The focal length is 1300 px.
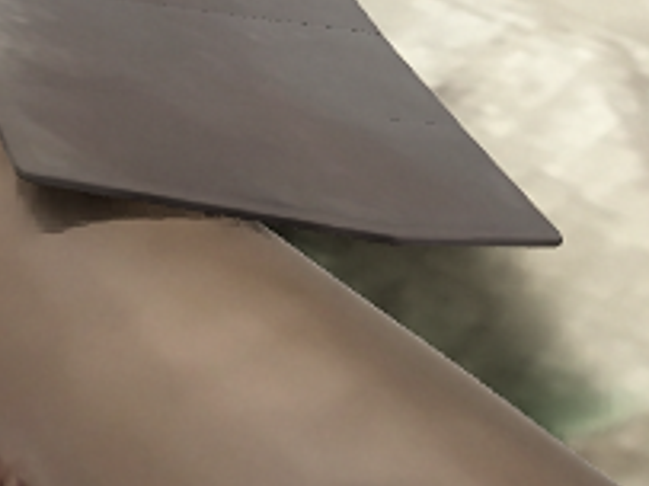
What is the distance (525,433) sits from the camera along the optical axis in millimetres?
96

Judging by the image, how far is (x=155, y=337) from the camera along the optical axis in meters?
0.100

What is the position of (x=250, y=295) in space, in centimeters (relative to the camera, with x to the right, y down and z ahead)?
(-0.6, 0.4, 10.3)

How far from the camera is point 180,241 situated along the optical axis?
107 mm

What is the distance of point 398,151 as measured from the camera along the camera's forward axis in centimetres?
13.4

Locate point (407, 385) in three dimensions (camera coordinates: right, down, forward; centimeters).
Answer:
(0.6, 1.1, 9.7)

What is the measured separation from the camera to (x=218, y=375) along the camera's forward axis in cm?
9.7

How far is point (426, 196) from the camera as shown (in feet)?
0.412

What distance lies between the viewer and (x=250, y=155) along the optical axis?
12.2cm

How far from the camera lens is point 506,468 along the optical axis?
91 mm
